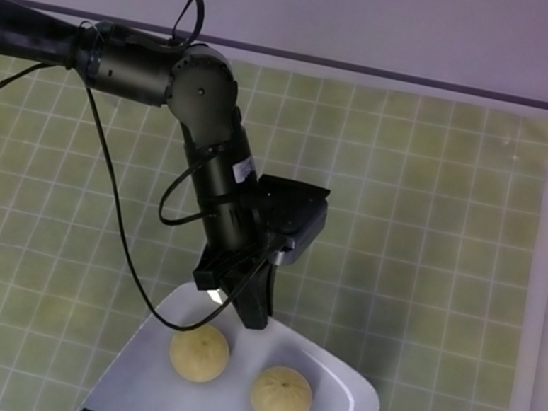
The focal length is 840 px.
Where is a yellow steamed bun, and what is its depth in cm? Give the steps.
Position in the image: (292, 394)
Edges: (250, 395), (311, 395)
Size in the image = 311 - 250 = 61 px
Real size: about 5.4 cm
Depth = focal length * real size / size in the image = 840 * 5.4 / 61 = 74.4 cm
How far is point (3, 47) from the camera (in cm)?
69.4
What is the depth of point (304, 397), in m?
0.745
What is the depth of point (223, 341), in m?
0.779
